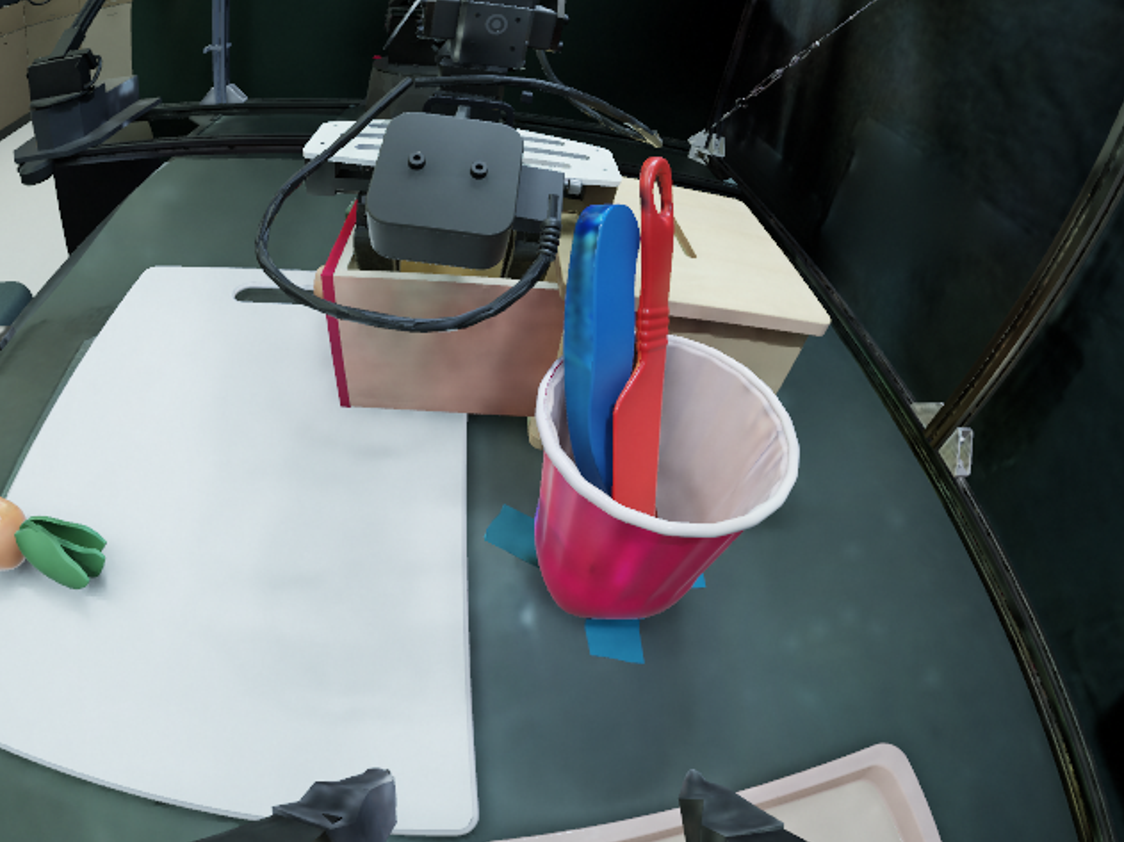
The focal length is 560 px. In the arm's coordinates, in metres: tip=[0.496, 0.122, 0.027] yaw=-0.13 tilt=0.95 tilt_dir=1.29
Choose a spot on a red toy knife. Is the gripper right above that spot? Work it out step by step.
Red toy knife: at (638, 474)
Where the gripper would land: (494, 811)
Error right in the image ~ 0.044 m
Error up in the image ~ 0.125 m
Image right, in the arm's axes = (cos(yaw), sin(yaw)) = (cos(-0.13), sin(-0.13)) = (0.992, -0.130)
Image up, in the arm's axes = (-sin(yaw), cos(yaw)) = (0.130, 0.992)
Move = error right * image right + error up * image up = 0.044 * (0.992, -0.130) + 0.125 * (0.130, 0.992) = (0.060, 0.118) m
Goal = tip + move = (0.496, 0.122) + (0.060, 0.118) = (0.556, 0.240) m
Length of the move = sqrt(0.060**2 + 0.118**2) = 0.132 m
Lined up (within 0.02 m)? 0.132 >= 0.02, so no
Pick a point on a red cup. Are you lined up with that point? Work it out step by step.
Red cup: at (727, 458)
Where the gripper would land: (494, 811)
Error right in the image ~ 0.086 m
Error up in the image ~ 0.137 m
Image right, in the arm's axes = (cos(yaw), sin(yaw)) = (cos(-0.13), sin(-0.13)) = (0.992, -0.130)
Image up, in the arm's axes = (-sin(yaw), cos(yaw)) = (0.130, 0.992)
Move = error right * image right + error up * image up = 0.086 * (0.992, -0.130) + 0.137 * (0.130, 0.992) = (0.103, 0.125) m
Goal = tip + move = (0.496, 0.122) + (0.103, 0.125) = (0.599, 0.247) m
Length of the move = sqrt(0.103**2 + 0.125**2) = 0.162 m
Lined up (within 0.02 m)? 0.162 >= 0.02, so no
